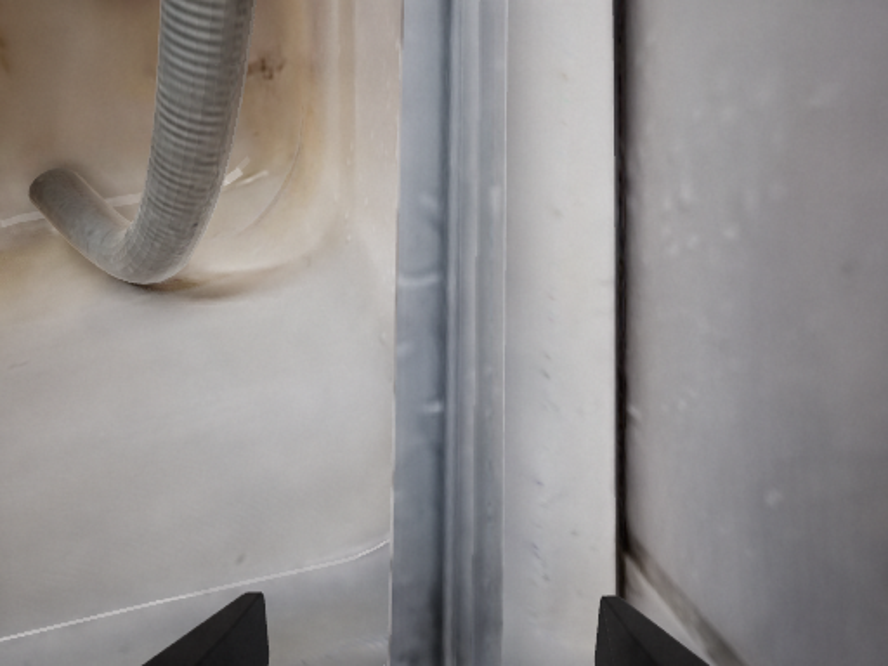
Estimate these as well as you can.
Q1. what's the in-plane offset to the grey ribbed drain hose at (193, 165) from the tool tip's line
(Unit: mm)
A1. 79 mm to the left, 62 mm up

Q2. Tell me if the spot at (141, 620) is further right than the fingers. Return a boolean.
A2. false

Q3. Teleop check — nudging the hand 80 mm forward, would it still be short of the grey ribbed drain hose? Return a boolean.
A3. true

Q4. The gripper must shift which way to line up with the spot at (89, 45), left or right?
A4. left

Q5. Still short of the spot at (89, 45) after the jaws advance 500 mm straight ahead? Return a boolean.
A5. false

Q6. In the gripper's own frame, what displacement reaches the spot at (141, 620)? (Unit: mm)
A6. 63 mm to the left, 26 mm down, 32 mm forward

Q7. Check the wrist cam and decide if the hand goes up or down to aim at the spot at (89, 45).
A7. up

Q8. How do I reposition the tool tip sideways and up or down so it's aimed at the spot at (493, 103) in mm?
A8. 9 mm to the right, 80 mm up

